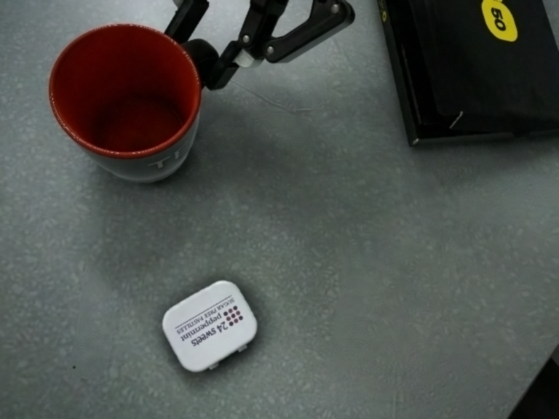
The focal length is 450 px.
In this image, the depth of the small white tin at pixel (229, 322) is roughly 31.7 cm.
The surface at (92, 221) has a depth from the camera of 33.4 cm.
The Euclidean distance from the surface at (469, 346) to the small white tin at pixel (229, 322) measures 19.5 cm.
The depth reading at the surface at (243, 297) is 32.4 cm.
